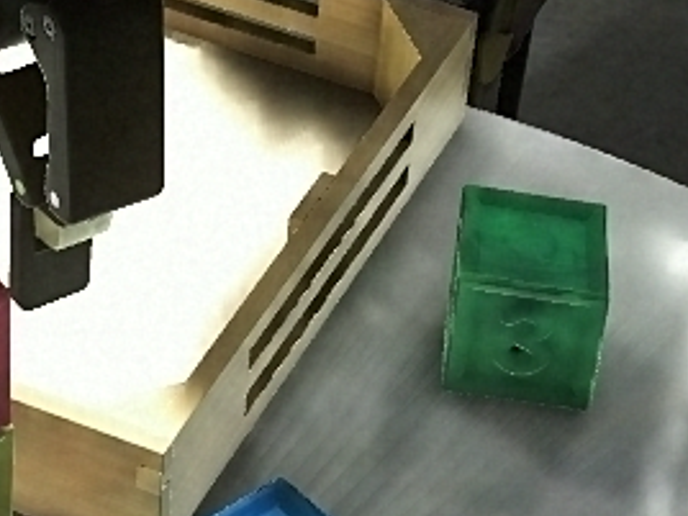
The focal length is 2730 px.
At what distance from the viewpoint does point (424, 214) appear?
104.9cm

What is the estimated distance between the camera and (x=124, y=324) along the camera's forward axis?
97.8 centimetres

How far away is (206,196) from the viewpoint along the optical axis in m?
1.038

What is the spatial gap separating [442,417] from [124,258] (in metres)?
0.135

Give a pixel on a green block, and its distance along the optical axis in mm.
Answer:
(558, 306), 946 mm

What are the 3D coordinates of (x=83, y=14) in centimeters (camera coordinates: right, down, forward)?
(-5.9, -5.5, 61.8)

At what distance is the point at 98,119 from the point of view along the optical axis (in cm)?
63.3

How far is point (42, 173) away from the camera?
65.9cm

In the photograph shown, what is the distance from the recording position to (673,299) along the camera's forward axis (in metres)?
1.023

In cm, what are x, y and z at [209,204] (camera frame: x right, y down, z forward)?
(-5.1, -2.0, 103.4)

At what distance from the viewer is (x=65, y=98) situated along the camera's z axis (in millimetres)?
626

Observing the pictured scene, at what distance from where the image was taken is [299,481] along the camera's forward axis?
93.3cm
